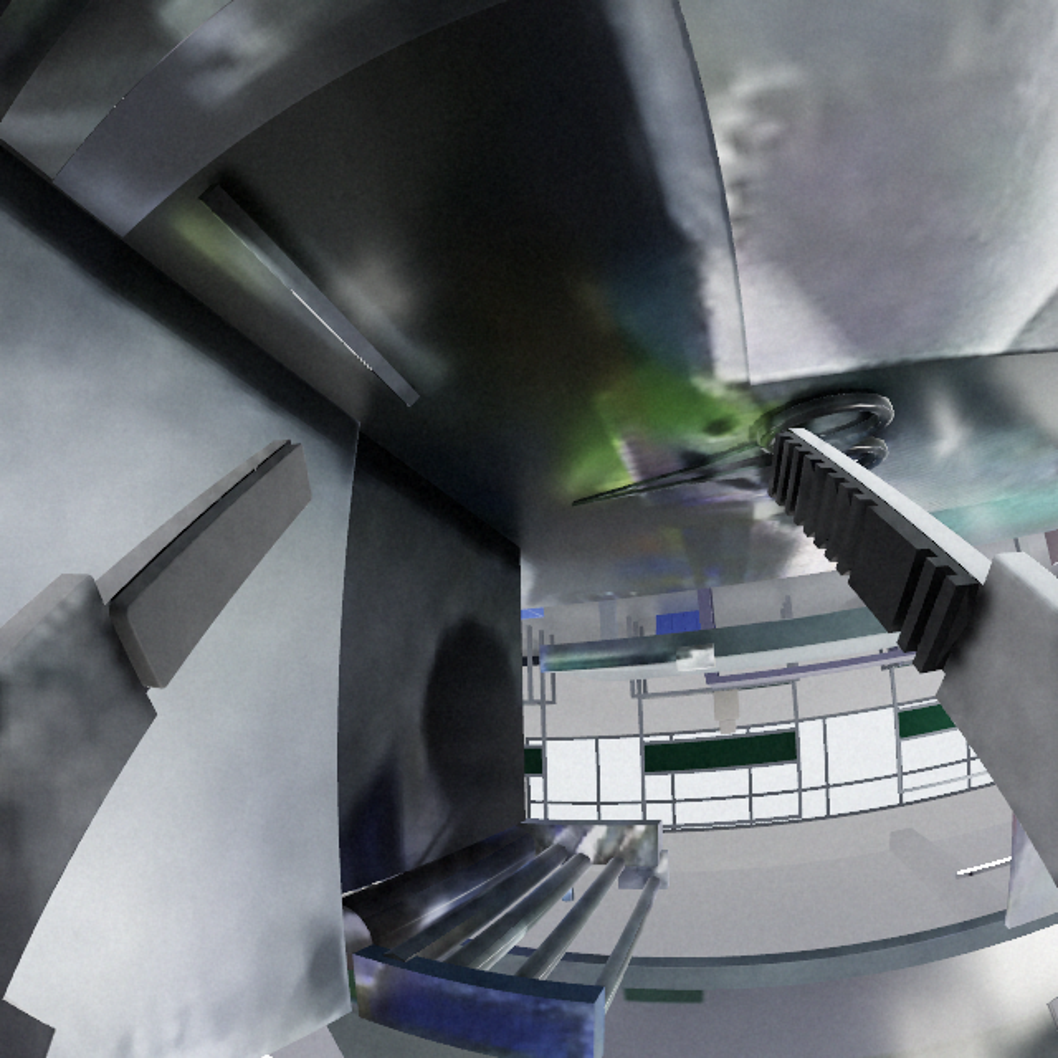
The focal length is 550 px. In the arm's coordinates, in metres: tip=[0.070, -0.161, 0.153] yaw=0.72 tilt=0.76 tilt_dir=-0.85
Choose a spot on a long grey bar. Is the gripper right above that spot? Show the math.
Long grey bar: pixel (384, 372)
Where the gripper would land: (530, 196)
Offset right in the picture ≈ -0.052 m
Offset up in the picture ≈ -0.066 m
Picture right, in the arm's axes = (cos(yaw), sin(yaw)) = (cos(0.72), sin(0.72)) = (0.752, 0.659)
Picture up, in the arm's axes = (-sin(yaw), cos(yaw)) = (-0.659, 0.752)
Move = offset right × picture right + offset up × picture up = -0.052 × (0.752, 0.659) + (-0.066) × (-0.659, 0.752) = (0.004, -0.084) m
Target = tip + move = (0.070, -0.161) + (0.004, -0.084) = (0.074, -0.245) m
Length of the move = √(0.004² + (-0.084)²) = 0.084 m
Lined up (within 0.02 m)? 0.084 ≥ 0.02, so no
